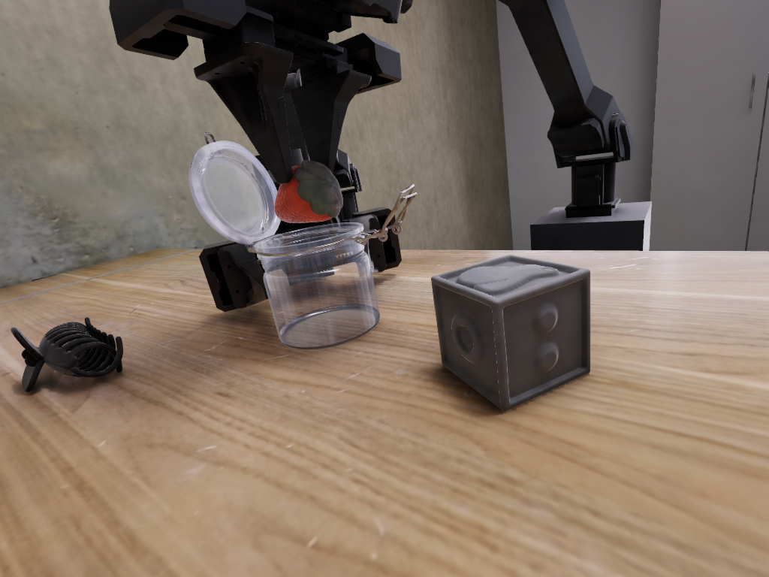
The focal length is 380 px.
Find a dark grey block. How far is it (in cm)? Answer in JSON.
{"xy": [499, 317], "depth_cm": 15.9}
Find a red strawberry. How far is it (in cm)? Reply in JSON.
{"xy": [312, 187], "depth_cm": 24.9}
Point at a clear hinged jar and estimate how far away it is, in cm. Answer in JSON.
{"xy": [309, 282], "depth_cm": 25.1}
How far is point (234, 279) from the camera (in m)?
0.344
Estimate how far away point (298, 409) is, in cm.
20.2
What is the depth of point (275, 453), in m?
0.172
